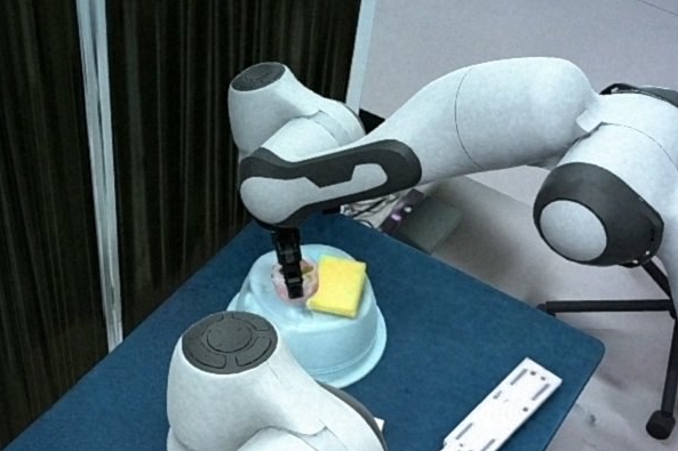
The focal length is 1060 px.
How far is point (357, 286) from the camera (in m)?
1.546
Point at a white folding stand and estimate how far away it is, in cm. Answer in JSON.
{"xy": [518, 392], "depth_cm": 155.6}
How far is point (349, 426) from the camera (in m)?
0.749
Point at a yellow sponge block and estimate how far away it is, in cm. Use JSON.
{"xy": [343, 287], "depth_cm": 154.3}
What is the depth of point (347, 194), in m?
1.167
